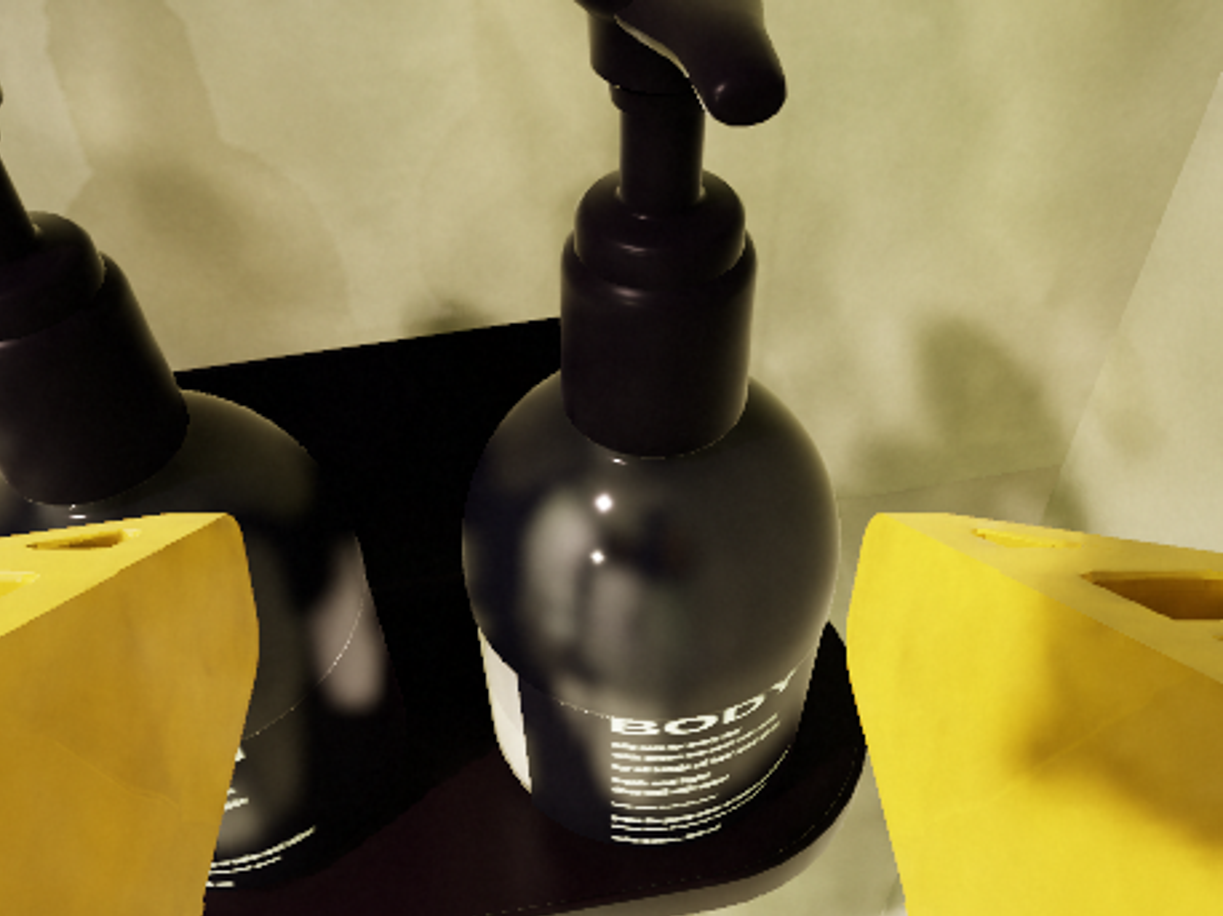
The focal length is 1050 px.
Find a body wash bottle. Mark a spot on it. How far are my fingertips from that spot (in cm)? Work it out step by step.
Where the fingertips would meet: at (552, 580), depth ≈ 8.5 cm
Body wash bottle: at (634, 695), depth ≈ 16.8 cm
Ahead = object depth - fingertip depth = 16.8 - 8.5 = 8.3 cm
Right of the fingertips ≈ 1.4 cm
Down from the fingertips ≈ 2.4 cm
Straight-line distance = sqrt(ahead^2 + right^2 + down^2) = sqrt(8.3^2 + 1.4^2 + 2.4^2) = 8.8 cm
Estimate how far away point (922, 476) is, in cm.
27.4
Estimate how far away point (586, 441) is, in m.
0.162
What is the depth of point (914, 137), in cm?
20.4
